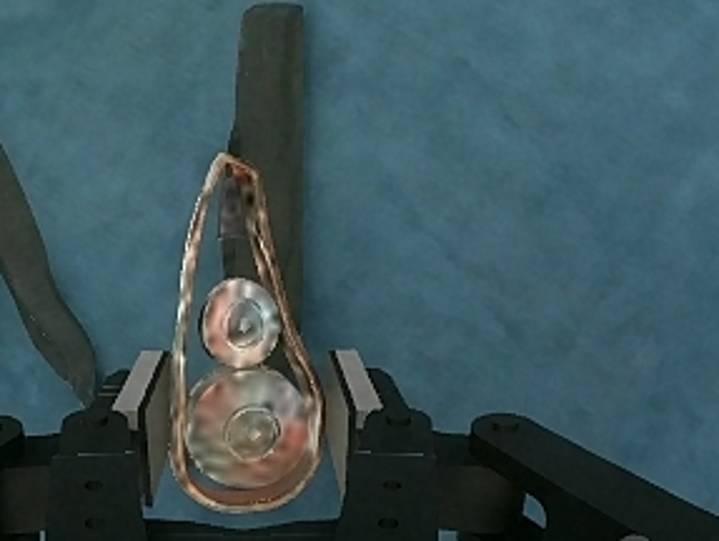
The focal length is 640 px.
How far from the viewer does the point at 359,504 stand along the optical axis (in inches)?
3.10

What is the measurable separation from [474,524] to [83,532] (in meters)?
0.069

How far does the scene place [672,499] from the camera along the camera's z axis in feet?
0.275

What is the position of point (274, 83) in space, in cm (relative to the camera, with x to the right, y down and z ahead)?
(-2.9, -6.4, 21.2)

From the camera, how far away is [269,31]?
210 millimetres

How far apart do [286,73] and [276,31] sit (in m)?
0.016

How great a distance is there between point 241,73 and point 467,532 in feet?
0.545

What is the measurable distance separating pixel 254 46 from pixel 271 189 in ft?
0.166

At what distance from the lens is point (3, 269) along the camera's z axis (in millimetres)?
229

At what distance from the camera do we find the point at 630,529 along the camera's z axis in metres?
0.079

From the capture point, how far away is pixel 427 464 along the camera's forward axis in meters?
0.089

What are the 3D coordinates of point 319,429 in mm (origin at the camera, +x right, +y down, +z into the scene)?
(-9, 38, 153)

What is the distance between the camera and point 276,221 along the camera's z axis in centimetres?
21.6

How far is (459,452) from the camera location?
0.369 ft

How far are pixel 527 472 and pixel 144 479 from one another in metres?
0.071

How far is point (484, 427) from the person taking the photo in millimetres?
111

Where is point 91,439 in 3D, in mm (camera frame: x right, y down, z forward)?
(-43, 30, 99)
